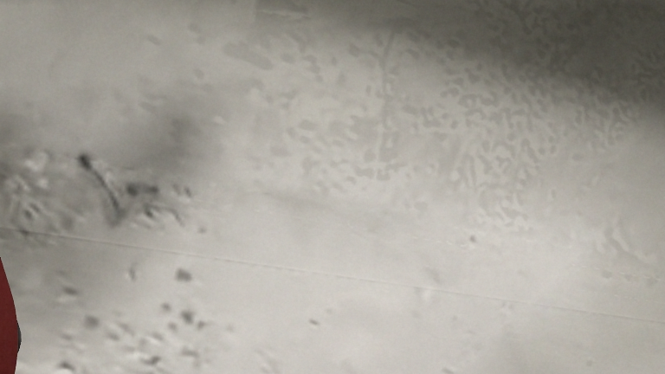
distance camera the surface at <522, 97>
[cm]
approximately 82.9 centimetres

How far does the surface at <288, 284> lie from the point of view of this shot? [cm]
approximately 75.5 centimetres

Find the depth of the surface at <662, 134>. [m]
approximately 0.906 metres

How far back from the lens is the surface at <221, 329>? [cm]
approximately 73.5 centimetres

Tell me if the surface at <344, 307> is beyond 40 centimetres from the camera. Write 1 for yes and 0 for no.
1

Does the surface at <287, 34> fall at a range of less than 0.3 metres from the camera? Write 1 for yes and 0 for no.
0

